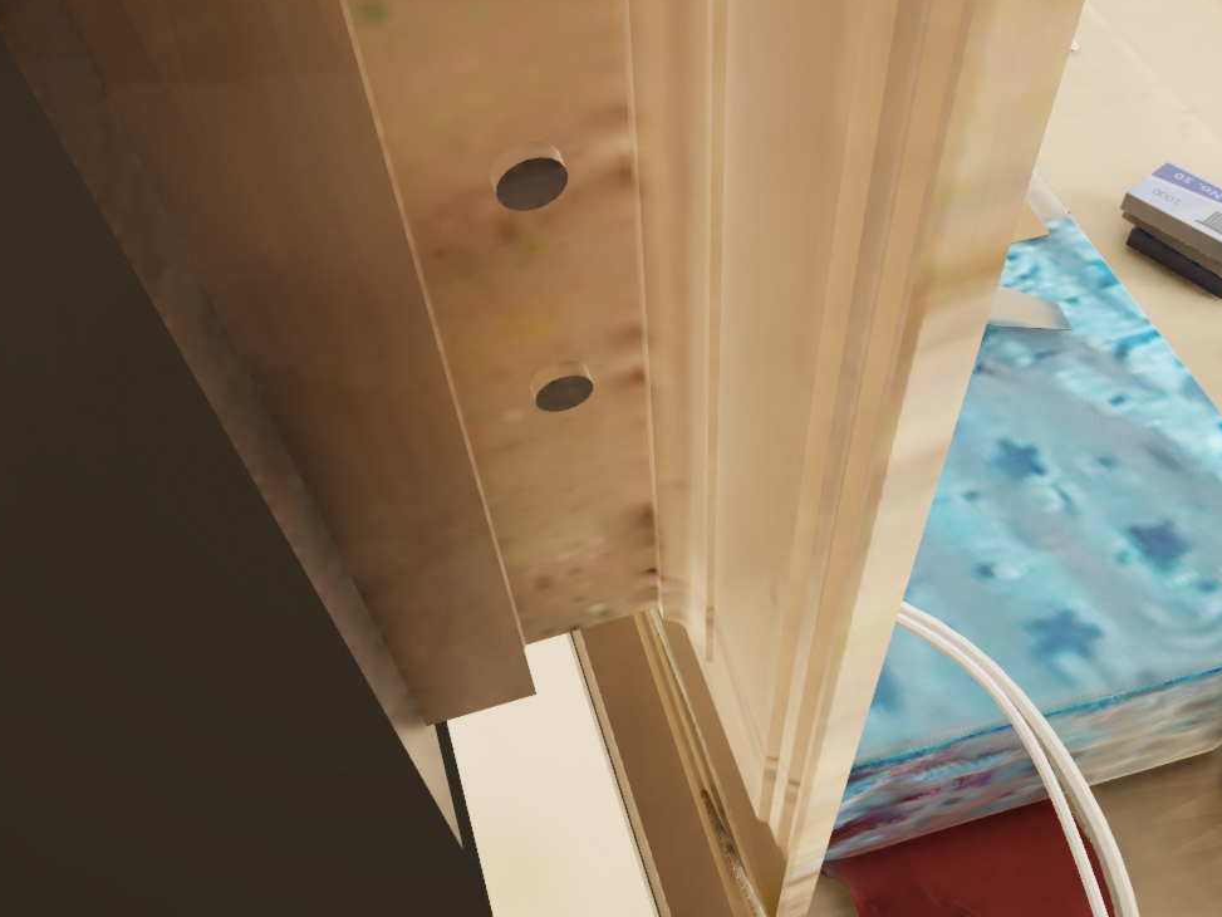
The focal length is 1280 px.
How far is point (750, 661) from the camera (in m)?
0.317
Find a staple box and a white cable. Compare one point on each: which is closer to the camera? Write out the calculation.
Staple box: at (1215, 211), depth ≈ 63.1 cm
White cable: at (1094, 901), depth ≈ 30.1 cm
Compare the depths: 30.1 < 63.1
Answer: white cable
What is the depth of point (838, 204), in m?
0.161
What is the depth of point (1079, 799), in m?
0.308
